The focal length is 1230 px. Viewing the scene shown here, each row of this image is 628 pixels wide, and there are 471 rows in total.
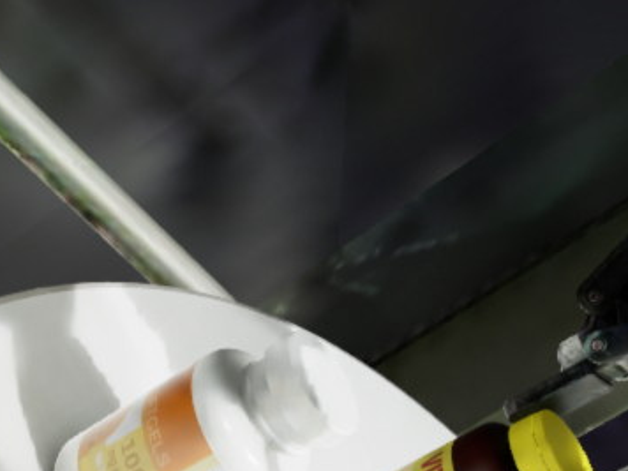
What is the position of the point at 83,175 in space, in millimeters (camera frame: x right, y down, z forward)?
(-169, -44, 910)

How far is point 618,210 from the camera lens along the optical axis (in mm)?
1041

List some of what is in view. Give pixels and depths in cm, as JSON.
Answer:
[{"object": "white bottle", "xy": [207, 420], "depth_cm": 40.8}, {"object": "white cylinder", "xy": [323, 417], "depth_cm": 40.4}]

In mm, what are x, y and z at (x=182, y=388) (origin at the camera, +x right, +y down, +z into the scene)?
(-45, 52, 420)

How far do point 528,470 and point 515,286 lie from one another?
2.080ft

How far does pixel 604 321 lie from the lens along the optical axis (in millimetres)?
461

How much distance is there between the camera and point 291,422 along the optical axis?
40.6 centimetres

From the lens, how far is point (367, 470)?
65.9 cm

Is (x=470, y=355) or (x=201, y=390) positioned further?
(x=470, y=355)

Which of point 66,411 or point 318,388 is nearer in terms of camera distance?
point 318,388

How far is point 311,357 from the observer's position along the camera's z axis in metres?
0.422

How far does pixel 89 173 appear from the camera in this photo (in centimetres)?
91.3

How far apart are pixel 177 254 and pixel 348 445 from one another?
334 millimetres

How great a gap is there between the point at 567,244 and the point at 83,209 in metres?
0.414

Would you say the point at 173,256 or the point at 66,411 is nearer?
the point at 66,411

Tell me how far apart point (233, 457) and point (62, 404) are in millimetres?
95

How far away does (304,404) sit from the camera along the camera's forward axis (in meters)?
0.403

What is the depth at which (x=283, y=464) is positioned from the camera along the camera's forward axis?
16.46 inches
